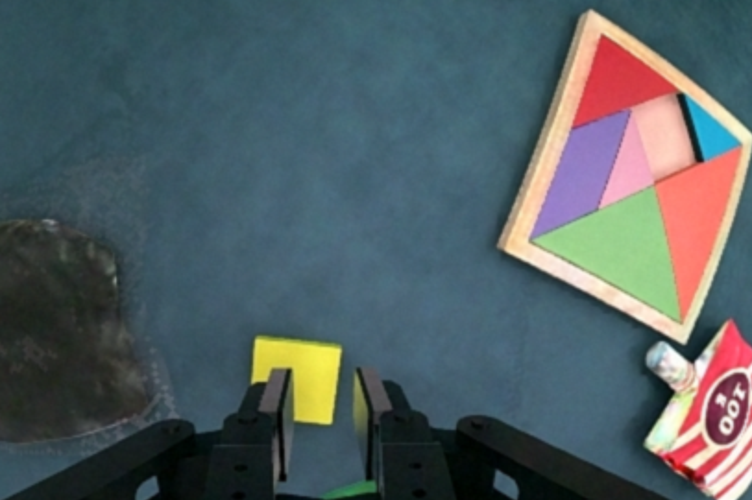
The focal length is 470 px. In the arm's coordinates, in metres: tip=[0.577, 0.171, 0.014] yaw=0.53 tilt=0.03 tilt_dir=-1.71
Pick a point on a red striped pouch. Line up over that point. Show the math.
Red striped pouch: at (743, 406)
Spot straight below the gripper: (324, 358)
Error right in the picture ~ 0.225 m
Error up in the picture ~ -0.034 m
Picture right, in the arm's axes = (cos(yaw), sin(yaw)) = (cos(0.53), sin(0.53)) = (0.863, 0.506)
Picture up, in the arm's axes = (-sin(yaw), cos(yaw)) = (-0.506, 0.863)
Move = error right * picture right + error up * picture up = 0.225 * (0.863, 0.506) + (-0.034) * (-0.506, 0.863) = (0.211, 0.085) m
New position = tip + move = (0.577, 0.171) + (0.211, 0.085) = (0.788, 0.256) m
Distance to move = sqrt(0.211**2 + 0.085**2) = 0.227 m
Lined up to begin with (within 0.02 m)? 0.227 >= 0.02, so no
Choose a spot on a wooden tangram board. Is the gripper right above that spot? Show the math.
Wooden tangram board: at (660, 148)
Spot straight below the gripper: (324, 358)
Error right in the picture ~ 0.158 m
Error up in the picture ~ 0.093 m
Picture right, in the arm's axes = (cos(yaw), sin(yaw)) = (cos(0.53), sin(0.53)) = (0.863, 0.506)
Picture up, in the arm's axes = (-sin(yaw), cos(yaw)) = (-0.506, 0.863)
Move = error right * picture right + error up * picture up = 0.158 * (0.863, 0.506) + 0.093 * (-0.506, 0.863) = (0.089, 0.160) m
New position = tip + move = (0.577, 0.171) + (0.089, 0.160) = (0.666, 0.331) m
Distance to move = sqrt(0.089**2 + 0.160**2) = 0.183 m
Lined up (within 0.02 m)? 0.183 >= 0.02, so no
